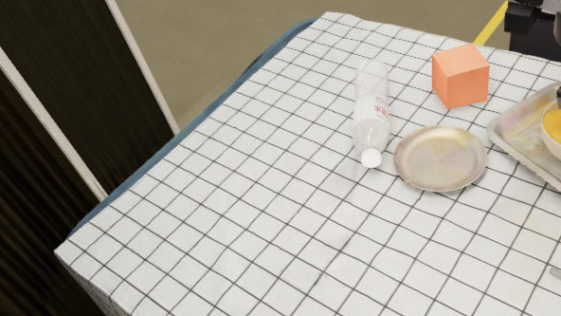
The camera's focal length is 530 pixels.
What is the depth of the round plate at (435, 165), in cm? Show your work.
Physical span ≈ 13.5 cm
Opposite edges: (393, 158), (486, 158)
Span in pixels = 486 - 393 = 93 px
Depth = focal length * physical span / span in pixels = 530 * 13.5 / 93 = 76.9 cm
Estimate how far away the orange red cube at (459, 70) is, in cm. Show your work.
Physical span ≈ 9.5 cm
Opposite edges: (454, 47), (467, 105)
Span in pixels = sqrt((467 - 454)^2 + (105 - 47)^2) = 59 px
Depth = focal length * physical span / span in pixels = 530 * 9.5 / 59 = 85.3 cm
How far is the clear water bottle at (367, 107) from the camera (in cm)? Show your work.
Physical span ≈ 5.3 cm
Opposite edges: (354, 107), (388, 107)
Span in pixels = 388 - 354 = 34 px
Depth = focal length * physical span / span in pixels = 530 * 5.3 / 34 = 82.6 cm
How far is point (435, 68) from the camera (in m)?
0.861
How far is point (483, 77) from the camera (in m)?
0.830
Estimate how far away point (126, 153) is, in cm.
122.5
